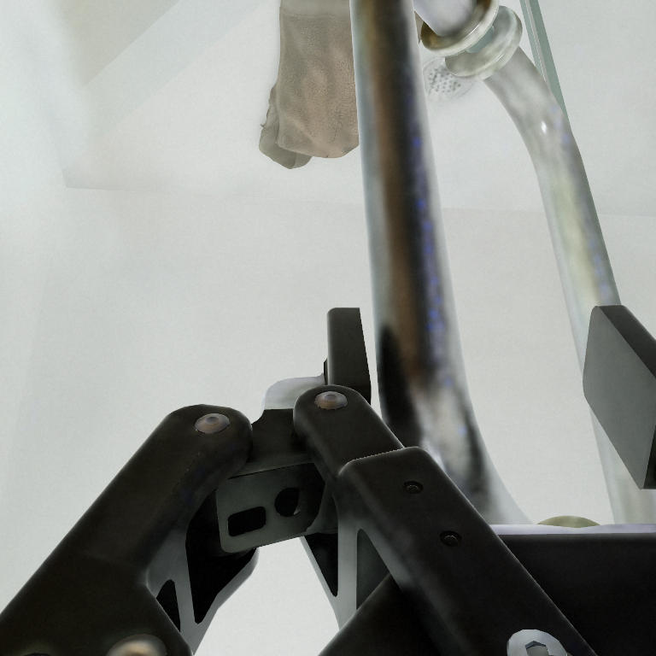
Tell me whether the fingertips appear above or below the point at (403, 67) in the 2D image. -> The fingertips appear below the point at (403, 67) in the 2D image.
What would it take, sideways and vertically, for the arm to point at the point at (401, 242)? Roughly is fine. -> It needs 0.02 meters left and 0.02 meters up.
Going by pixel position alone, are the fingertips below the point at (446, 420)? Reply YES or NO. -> NO.
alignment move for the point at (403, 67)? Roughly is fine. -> Move 0.01 meters left and 0.05 meters up.
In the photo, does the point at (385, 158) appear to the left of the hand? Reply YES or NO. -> YES
